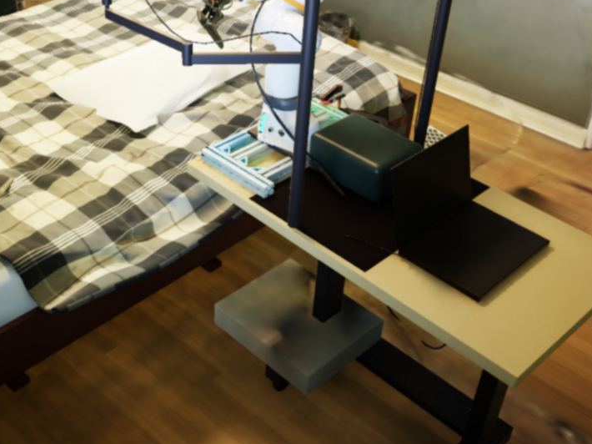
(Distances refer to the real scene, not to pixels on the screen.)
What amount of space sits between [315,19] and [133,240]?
92.2 cm

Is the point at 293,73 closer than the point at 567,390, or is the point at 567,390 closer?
the point at 293,73

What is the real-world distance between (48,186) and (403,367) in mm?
1264

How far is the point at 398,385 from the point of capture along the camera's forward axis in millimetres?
2542

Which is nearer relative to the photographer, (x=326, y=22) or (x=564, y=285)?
(x=564, y=285)

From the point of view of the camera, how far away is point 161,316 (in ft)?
9.464

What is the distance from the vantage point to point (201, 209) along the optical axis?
251.0 centimetres

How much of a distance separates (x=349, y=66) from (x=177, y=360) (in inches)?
51.13

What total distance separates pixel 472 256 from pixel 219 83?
4.187 ft

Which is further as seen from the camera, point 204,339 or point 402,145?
point 204,339

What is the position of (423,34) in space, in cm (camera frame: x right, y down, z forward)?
(69.3, -102.2, 438.4)

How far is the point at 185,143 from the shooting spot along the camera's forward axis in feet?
8.658

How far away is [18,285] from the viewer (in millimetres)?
2166

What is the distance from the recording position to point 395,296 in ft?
6.488

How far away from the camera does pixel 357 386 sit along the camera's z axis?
2.689 metres

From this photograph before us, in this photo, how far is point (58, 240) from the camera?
2.228 m

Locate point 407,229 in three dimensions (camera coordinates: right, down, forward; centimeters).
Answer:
(29.1, 2.1, 210.9)
